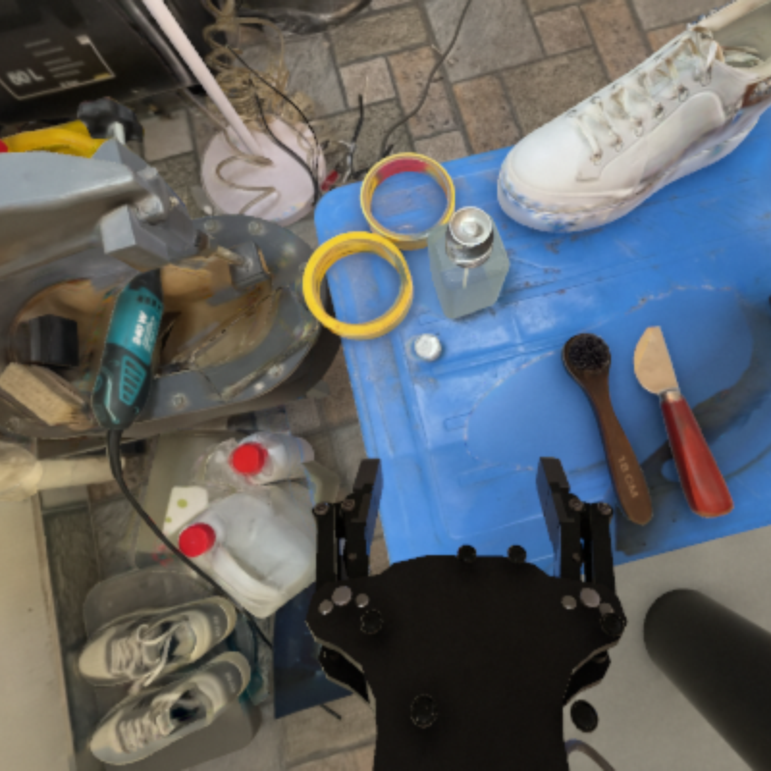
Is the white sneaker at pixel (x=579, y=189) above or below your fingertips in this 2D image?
above
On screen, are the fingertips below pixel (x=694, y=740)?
no
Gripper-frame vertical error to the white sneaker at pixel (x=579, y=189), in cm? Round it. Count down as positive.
-9
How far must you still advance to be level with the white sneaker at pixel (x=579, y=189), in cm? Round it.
26
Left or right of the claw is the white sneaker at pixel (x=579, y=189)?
right
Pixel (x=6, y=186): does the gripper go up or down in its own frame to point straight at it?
up
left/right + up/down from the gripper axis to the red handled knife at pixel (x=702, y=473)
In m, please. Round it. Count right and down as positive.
(0.21, 0.11)
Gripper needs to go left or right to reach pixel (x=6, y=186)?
left
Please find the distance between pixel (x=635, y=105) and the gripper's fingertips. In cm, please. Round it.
35
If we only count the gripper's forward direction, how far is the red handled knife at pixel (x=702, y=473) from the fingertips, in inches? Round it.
5
